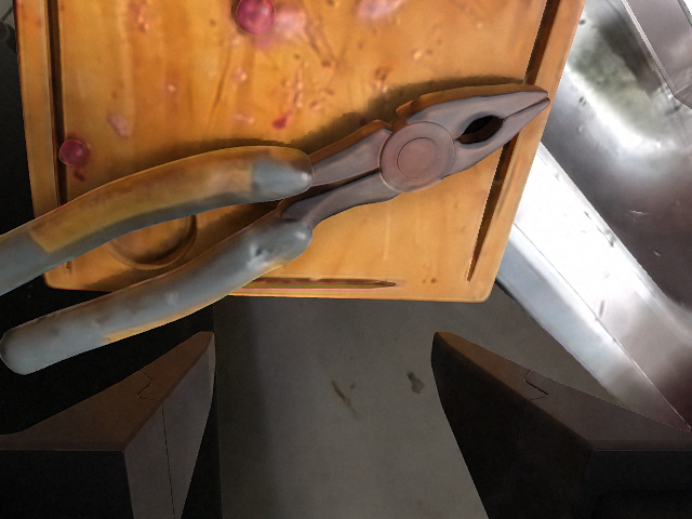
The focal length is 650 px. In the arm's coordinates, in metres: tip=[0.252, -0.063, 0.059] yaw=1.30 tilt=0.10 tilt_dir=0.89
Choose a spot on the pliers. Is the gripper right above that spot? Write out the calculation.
Pliers: at (35, 248)
Going straight down, the gripper lands at: (297, 241)
Offset right in the picture ≈ -0.090 m
Offset up in the picture ≈ 0.002 m
Picture right, in the arm's axes = (cos(yaw), sin(yaw)) = (cos(1.30), sin(1.30)) = (0.267, 0.964)
Picture up, in the arm's axes = (-sin(yaw), cos(yaw)) = (-0.964, 0.267)
Move = offset right · picture right + offset up · picture up = -0.090 · (0.267, 0.964) + 0.002 · (-0.964, 0.267) = (-0.026, -0.086) m
New position = tip + move = (0.252, -0.063) + (-0.026, -0.086) = (0.226, -0.149) m
Length of the move = √((-0.026)² + (-0.086)²) = 0.090 m
Lined up (within 0.02 m)? 0.090 ≥ 0.02, so no
